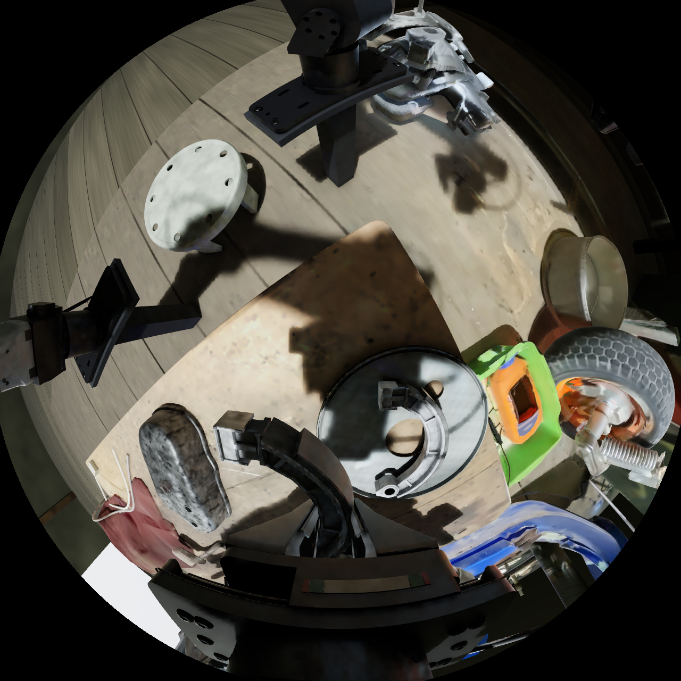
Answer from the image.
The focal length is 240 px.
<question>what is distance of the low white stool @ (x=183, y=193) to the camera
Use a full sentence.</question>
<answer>The scene depth at the low white stool @ (x=183, y=193) is 32.9 centimeters.</answer>
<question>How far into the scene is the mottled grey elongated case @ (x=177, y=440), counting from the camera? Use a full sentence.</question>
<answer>As far as I can tell, the mottled grey elongated case @ (x=177, y=440) is 20.2 centimeters from the camera.</answer>
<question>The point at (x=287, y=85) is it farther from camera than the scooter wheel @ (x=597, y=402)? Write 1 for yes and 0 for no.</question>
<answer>0</answer>
